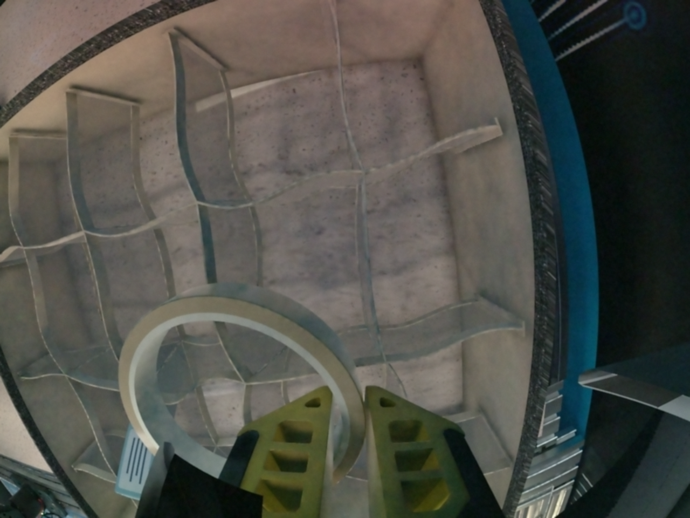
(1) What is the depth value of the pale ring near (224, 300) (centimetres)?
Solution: ~8.7 centimetres
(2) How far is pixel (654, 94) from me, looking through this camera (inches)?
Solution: ~4.0 inches
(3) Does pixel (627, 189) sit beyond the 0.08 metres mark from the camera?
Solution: yes
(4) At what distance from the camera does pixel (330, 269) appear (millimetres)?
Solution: ~200 millimetres
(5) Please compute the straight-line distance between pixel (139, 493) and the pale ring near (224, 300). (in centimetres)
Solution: ~15.7 centimetres
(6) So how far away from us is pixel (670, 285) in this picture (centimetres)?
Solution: ~12.5 centimetres
